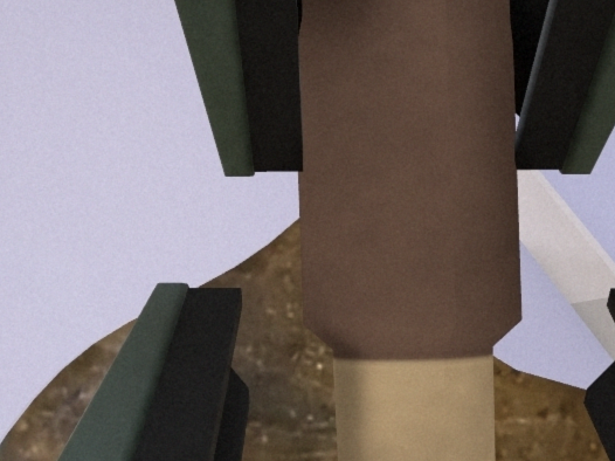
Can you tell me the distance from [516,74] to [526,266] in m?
0.143

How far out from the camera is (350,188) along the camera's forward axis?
0.328 ft

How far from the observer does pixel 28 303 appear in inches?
9.78

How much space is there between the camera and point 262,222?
249mm

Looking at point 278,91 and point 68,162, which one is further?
point 68,162

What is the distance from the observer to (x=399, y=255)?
0.096 m

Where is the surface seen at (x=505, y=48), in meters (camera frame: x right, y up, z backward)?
(0.030, 0.027, -0.106)

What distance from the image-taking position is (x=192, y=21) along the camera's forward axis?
90mm

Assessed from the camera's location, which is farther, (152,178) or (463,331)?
(152,178)

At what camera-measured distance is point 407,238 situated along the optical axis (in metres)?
0.096

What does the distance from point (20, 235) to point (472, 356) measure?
195 mm

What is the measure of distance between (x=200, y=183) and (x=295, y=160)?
0.148m

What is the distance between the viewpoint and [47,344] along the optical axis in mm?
247

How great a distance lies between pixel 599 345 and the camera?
24.1 cm

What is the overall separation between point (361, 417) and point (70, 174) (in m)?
0.183

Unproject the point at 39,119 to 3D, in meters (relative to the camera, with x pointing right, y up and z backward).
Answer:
(-0.094, 0.039, -0.256)

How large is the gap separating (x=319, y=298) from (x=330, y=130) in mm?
24

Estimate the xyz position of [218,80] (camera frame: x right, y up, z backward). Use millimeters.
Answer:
(-12, 20, -96)

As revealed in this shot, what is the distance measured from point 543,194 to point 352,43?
0.125 metres

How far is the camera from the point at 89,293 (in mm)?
248

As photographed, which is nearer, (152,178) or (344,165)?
(344,165)
